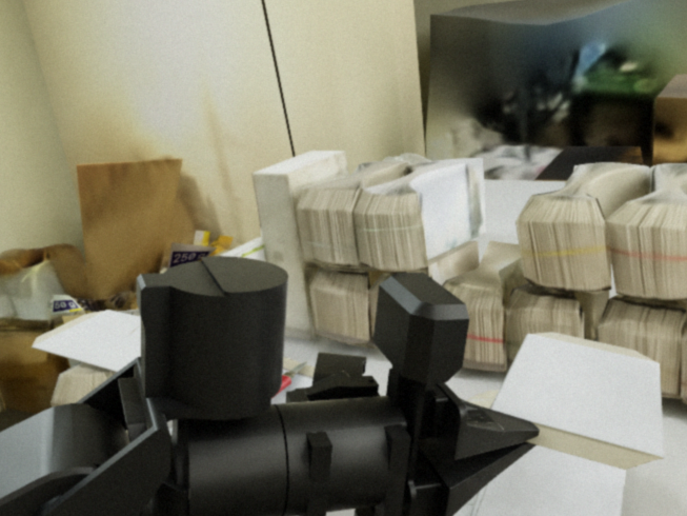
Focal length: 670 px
Query: am i right that the spot at pixel (421, 140) is further from camera than the spot at pixel (629, 203)
Write 1 for yes and 0 for no.
Result: 1
Query: Give the 3D distance separating the spot at pixel (118, 315) and the spot at pixel (421, 140). A rough figure will do.
Result: 168 cm
Query: What depth does the camera see the spot at pixel (271, 433) at? A rough figure will do.
Result: 32 cm
Query: How far is the spot at pixel (162, 323) from me, looking through this camera? A rough figure will do.
Result: 29 cm
Query: Depth of the spot at pixel (118, 315) from the viewer? A rough figure will do.
Result: 79 cm
Query: Estimate how far from the lens the spot at pixel (538, 370) is. A rough figure will do.
Result: 48 cm
Query: Along the viewing direction, how far away is the spot at pixel (311, 169)? A rough figure will do.
Result: 88 cm
